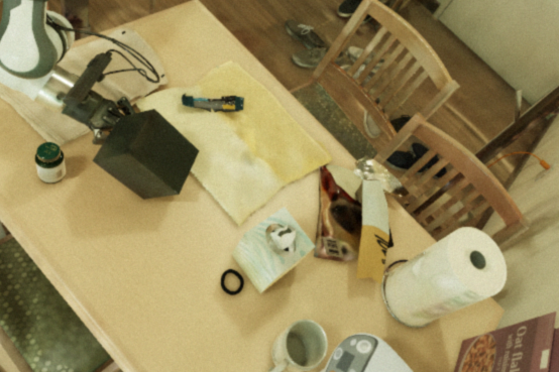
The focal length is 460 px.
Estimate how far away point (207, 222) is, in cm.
107.5
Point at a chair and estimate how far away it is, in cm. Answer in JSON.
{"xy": [325, 112], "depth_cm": 184.6}
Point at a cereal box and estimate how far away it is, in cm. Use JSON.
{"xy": [542, 363], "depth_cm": 87.3}
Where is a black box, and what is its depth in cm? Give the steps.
Pixel: (139, 147)
Endpoints: (113, 127), (184, 181)
Apparent size = √((184 - 113)² + (181 - 127)²) = 89 px
Actual size ≈ 19.0 cm
Distance from the camera = focal length × actual size / apparent size = 460 × 19.0 / 89 = 98.2 cm
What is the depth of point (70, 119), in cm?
106.8
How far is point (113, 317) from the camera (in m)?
0.899
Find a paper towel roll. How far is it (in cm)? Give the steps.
Pixel: (456, 270)
Endpoints: (431, 246), (458, 310)
Apparent size = √((458 - 431)² + (310 - 246)²) = 69 px
Actual size ≈ 14.4 cm
Distance from the camera = focal length × actual size / apparent size = 460 × 14.4 / 69 = 96.0 cm
